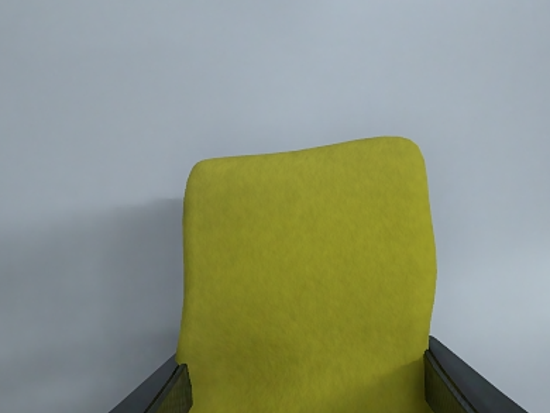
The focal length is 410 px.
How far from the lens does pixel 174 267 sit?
0.149 metres

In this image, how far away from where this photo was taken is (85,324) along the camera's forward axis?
146 millimetres

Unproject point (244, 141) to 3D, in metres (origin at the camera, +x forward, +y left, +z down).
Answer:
(0.157, 0.010, -0.024)

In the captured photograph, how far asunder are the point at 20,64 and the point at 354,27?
0.126 meters

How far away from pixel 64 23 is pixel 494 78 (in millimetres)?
168

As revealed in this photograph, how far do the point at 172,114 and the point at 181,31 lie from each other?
34 millimetres

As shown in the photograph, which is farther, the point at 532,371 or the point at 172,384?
the point at 532,371

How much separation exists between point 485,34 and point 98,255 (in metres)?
0.172

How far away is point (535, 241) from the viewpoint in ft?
0.472

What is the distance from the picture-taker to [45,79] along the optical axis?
0.543 ft

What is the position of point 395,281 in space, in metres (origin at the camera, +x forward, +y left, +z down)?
(0.085, -0.026, 0.016)

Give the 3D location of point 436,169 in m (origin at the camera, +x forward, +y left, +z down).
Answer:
(0.151, -0.062, -0.014)

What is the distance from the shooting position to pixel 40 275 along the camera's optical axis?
0.493ft

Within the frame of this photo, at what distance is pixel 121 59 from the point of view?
166 millimetres

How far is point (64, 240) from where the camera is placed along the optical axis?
15.2 cm

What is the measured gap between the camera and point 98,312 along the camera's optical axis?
147 millimetres

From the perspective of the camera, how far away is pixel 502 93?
0.514 feet

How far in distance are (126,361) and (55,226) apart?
0.174ft

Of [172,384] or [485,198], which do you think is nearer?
[172,384]

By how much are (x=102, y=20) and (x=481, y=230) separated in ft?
0.540
